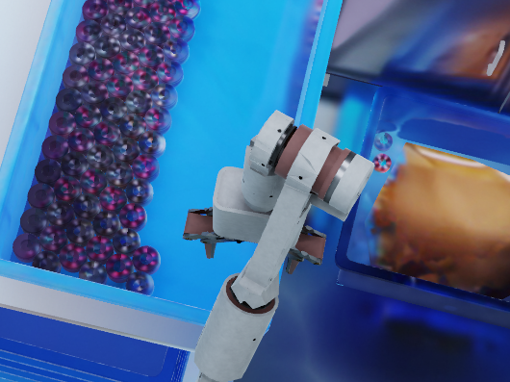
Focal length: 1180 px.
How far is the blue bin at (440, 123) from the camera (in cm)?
213.7
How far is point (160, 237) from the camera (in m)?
1.491
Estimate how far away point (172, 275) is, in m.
1.475
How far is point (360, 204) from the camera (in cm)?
223.9
